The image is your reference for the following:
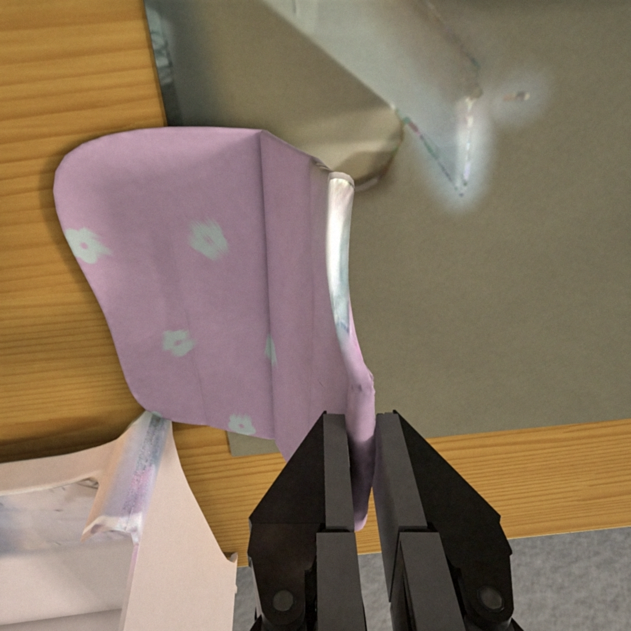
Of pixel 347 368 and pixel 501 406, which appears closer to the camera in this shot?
pixel 347 368

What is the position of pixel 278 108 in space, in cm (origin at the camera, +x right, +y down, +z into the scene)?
(-1.5, -8.3, 17.2)

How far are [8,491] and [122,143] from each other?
0.640 feet

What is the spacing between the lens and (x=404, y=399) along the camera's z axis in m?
0.273

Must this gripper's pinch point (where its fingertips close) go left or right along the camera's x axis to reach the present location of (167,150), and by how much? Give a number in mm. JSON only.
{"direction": "left", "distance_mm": 70}

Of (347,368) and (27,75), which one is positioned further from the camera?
(27,75)

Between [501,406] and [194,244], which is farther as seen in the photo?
[501,406]

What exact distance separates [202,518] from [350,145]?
25.2 centimetres

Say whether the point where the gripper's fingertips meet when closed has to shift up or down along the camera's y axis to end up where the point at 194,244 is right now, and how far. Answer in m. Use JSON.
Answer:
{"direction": "up", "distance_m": 0.072}

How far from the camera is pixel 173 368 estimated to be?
0.231 metres

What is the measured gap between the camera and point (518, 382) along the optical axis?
0.272 m

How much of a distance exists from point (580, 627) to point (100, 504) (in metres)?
0.418

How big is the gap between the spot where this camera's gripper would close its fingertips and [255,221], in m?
0.103

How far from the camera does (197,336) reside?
218mm

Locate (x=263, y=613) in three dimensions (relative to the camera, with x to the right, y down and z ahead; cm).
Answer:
(-0.9, 5.2, 7.6)

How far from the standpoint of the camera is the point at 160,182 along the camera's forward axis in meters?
0.174

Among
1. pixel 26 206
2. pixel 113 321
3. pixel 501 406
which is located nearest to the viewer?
pixel 26 206

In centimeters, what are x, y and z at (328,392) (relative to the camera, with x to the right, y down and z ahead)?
(0.5, 2.8, 15.5)

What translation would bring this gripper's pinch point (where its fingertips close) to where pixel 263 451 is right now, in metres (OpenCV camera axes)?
(-0.048, 0.051, 0.164)

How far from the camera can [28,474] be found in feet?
0.781

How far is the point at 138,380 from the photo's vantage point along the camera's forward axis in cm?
23.6

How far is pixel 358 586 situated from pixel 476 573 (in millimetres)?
23

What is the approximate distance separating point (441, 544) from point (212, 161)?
0.490 feet

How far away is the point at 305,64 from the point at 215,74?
0.035m

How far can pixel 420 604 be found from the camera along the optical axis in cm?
7.6

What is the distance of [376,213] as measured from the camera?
201mm

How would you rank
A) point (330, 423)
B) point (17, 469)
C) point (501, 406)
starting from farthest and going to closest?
point (501, 406) → point (17, 469) → point (330, 423)
